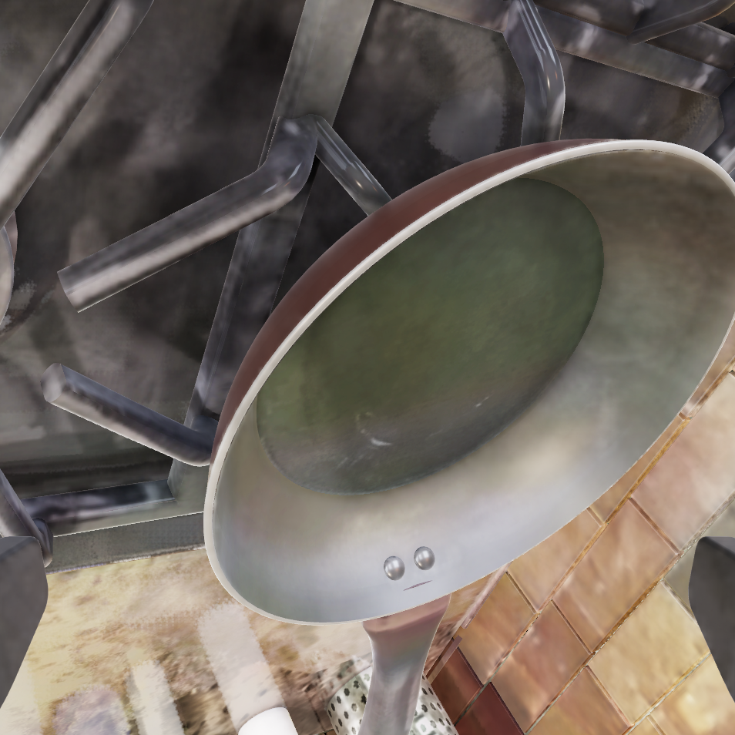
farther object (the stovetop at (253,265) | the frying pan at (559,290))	the frying pan
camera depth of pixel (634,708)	51 cm
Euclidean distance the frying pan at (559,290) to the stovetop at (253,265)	11 cm
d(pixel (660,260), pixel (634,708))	36 cm
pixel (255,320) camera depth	26 cm
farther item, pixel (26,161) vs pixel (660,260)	pixel (660,260)
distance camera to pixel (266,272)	25 cm
